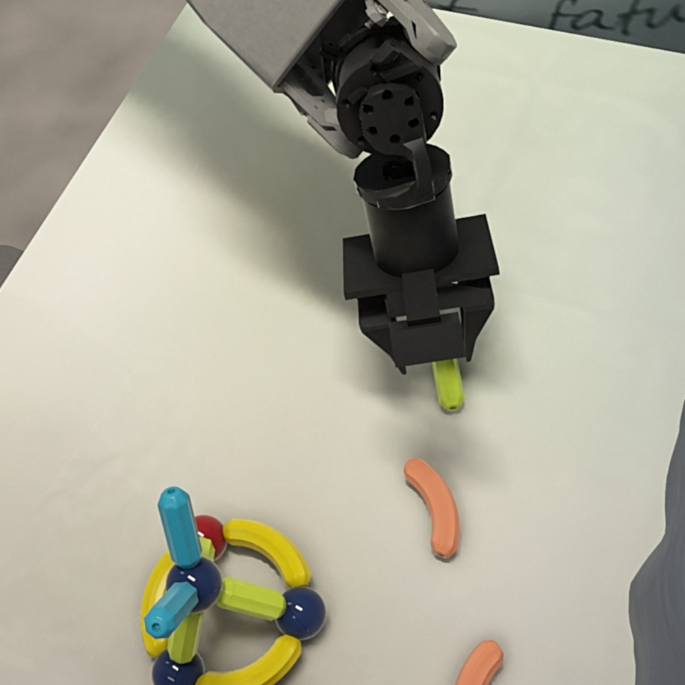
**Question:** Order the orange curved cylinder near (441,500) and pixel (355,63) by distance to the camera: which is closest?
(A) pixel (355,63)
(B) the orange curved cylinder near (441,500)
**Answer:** A

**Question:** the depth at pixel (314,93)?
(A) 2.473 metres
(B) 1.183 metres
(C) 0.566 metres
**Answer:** C

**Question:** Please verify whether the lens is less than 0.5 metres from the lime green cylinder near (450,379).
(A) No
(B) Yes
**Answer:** A

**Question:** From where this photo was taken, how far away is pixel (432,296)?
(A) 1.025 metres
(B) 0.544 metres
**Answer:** B

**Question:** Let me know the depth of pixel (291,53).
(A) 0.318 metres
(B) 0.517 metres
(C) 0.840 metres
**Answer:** B

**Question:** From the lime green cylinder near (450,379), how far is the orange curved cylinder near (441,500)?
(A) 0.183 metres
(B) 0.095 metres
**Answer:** B

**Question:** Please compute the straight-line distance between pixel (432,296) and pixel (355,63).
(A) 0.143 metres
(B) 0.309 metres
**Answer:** A

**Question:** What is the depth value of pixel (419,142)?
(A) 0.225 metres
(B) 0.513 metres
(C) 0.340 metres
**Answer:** B

